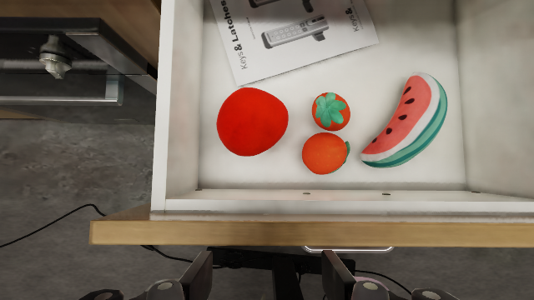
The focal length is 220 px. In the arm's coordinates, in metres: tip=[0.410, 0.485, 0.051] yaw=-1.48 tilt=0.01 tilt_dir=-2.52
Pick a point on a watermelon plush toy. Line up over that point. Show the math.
Watermelon plush toy: pixel (398, 135)
Going straight down, the gripper lands at: (266, 242)
Error right in the picture ~ 0.152 m
Error up in the picture ~ 0.097 m
Picture right, in the arm's axes = (cos(yaw), sin(yaw)) = (cos(-1.48), sin(-1.48)) = (0.091, -0.996)
Picture up, in the arm's axes = (-sin(yaw), cos(yaw)) = (0.996, 0.091)
Move = error right * picture right + error up * picture up = 0.152 * (0.091, -0.996) + 0.097 * (0.996, 0.091) = (0.110, -0.143) m
Goal = tip + move = (0.410, 0.485) + (0.110, -0.143) = (0.520, 0.342) m
Length of the move = sqrt(0.110**2 + (-0.143)**2) = 0.180 m
Already lined up (within 0.02 m)? 0.180 >= 0.02, so no
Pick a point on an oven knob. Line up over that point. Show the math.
Oven knob: pixel (58, 63)
Going straight down, the gripper lands at: (266, 242)
Error right in the picture ~ -0.325 m
Error up in the picture ~ 0.218 m
Picture right, in the arm's axes = (cos(yaw), sin(yaw)) = (cos(-1.48), sin(-1.48)) = (0.091, -0.996)
Picture up, in the arm's axes = (-sin(yaw), cos(yaw)) = (0.996, 0.091)
Move = error right * picture right + error up * picture up = -0.325 * (0.091, -0.996) + 0.218 * (0.996, 0.091) = (0.188, 0.344) m
Goal = tip + move = (0.410, 0.485) + (0.188, 0.344) = (0.598, 0.829) m
Length of the move = sqrt(0.188**2 + 0.344**2) = 0.392 m
Already lined up (within 0.02 m)? 0.392 >= 0.02, so no
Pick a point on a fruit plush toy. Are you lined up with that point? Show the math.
Fruit plush toy: pixel (331, 154)
Going straight down, the gripper lands at: (266, 242)
Error right in the picture ~ 0.076 m
Error up in the picture ~ 0.073 m
Picture right, in the arm's axes = (cos(yaw), sin(yaw)) = (cos(-1.48), sin(-1.48)) = (0.091, -0.996)
Picture up, in the arm's axes = (-sin(yaw), cos(yaw)) = (0.996, 0.091)
Move = error right * picture right + error up * picture up = 0.076 * (0.091, -0.996) + 0.073 * (0.996, 0.091) = (0.080, -0.069) m
Goal = tip + move = (0.410, 0.485) + (0.080, -0.069) = (0.490, 0.416) m
Length of the move = sqrt(0.080**2 + (-0.069)**2) = 0.106 m
Lined up (within 0.02 m)? 0.106 >= 0.02, so no
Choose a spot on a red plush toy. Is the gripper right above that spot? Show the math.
Red plush toy: pixel (254, 132)
Going straight down, the gripper lands at: (266, 242)
Error right in the picture ~ -0.012 m
Error up in the picture ~ 0.093 m
Picture right, in the arm's axes = (cos(yaw), sin(yaw)) = (cos(-1.48), sin(-1.48)) = (0.091, -0.996)
Picture up, in the arm's axes = (-sin(yaw), cos(yaw)) = (0.996, 0.091)
Move = error right * picture right + error up * picture up = -0.012 * (0.091, -0.996) + 0.093 * (0.996, 0.091) = (0.092, 0.020) m
Goal = tip + move = (0.410, 0.485) + (0.092, 0.020) = (0.502, 0.505) m
Length of the move = sqrt(0.092**2 + 0.020**2) = 0.094 m
Lined up (within 0.02 m)? 0.094 >= 0.02, so no
